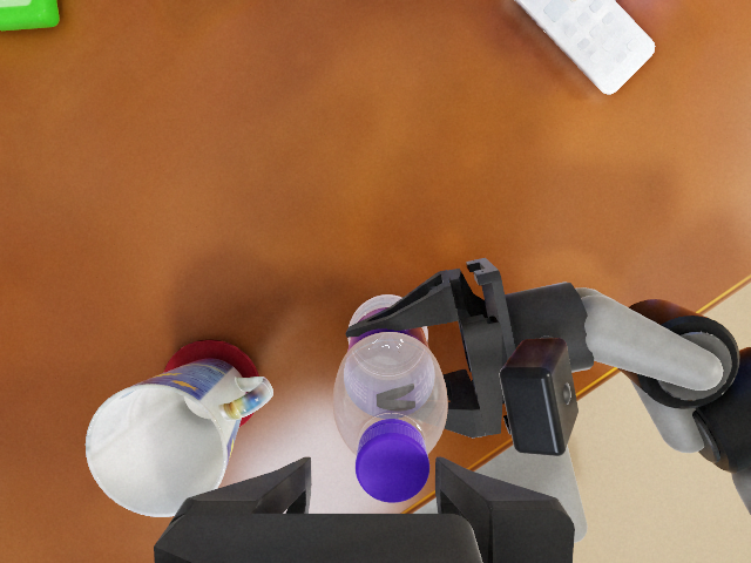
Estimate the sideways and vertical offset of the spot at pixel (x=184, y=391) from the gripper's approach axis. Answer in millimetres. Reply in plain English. Aligning the claw with the spot at pixel (x=184, y=391) in the gripper's frame takes 123 millimeters to the left and 14 millimeters down.
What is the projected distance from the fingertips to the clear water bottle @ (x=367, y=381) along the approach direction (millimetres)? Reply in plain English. The fingertips would draw even with the clear water bottle @ (x=367, y=381) after a forward move of 42 millimeters.
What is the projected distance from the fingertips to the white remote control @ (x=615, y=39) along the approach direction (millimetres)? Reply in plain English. The fingertips would draw even with the white remote control after a forward move of 211 millimeters.
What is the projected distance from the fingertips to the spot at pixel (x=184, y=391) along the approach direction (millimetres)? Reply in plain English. The fingertips would draw even with the spot at pixel (x=184, y=391) after a forward move of 120 millimeters.
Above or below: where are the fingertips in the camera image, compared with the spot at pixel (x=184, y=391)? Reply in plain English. The fingertips appear below the spot at pixel (x=184, y=391) in the camera image.
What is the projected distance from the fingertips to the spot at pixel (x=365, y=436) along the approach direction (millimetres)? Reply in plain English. The fingertips would draw even with the spot at pixel (x=365, y=436) after a forward move of 10 millimeters.
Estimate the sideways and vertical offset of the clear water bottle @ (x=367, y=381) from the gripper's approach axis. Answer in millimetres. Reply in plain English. The alignment correction needed for the clear water bottle @ (x=367, y=381) in gripper coordinates is 3 millimeters to the left and 22 millimeters up.
